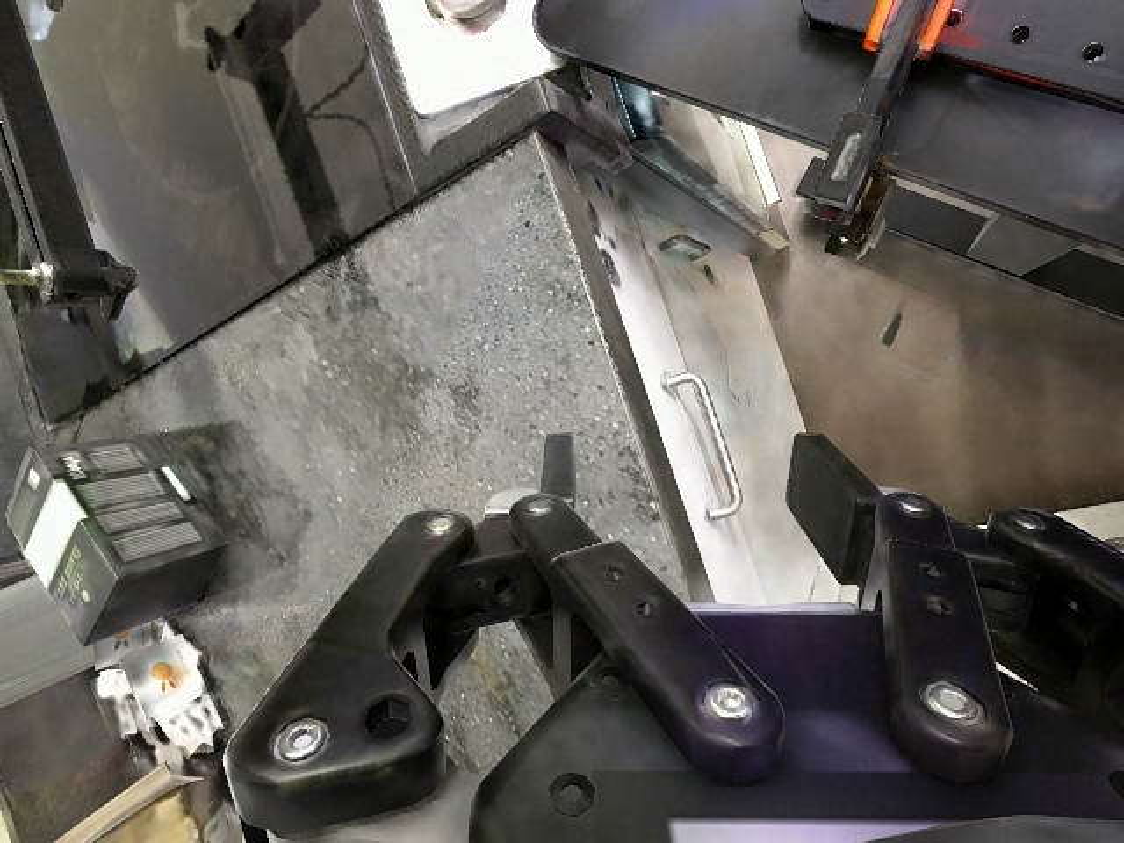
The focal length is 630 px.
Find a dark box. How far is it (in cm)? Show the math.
Position in the image: (144, 540)
Edges: (64, 444), (168, 614)
Size in the image = sqrt((168 - 64)**2 + (614 - 444)**2) = 199 px
Real size ~ 15.7 cm
Depth = focal length * real size / size in the image = 630 * 15.7 / 199 = 49.7 cm
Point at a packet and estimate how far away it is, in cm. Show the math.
Position in the image: (169, 680)
Edges: (151, 646), (176, 705)
Size in the image = sqrt((176 - 151)**2 + (705 - 646)**2) = 64 px
Real size ~ 5.5 cm
Depth = focal length * real size / size in the image = 630 * 5.5 / 64 = 54.1 cm
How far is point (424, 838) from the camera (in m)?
0.07
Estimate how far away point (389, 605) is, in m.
0.09
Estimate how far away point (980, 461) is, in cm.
100.5
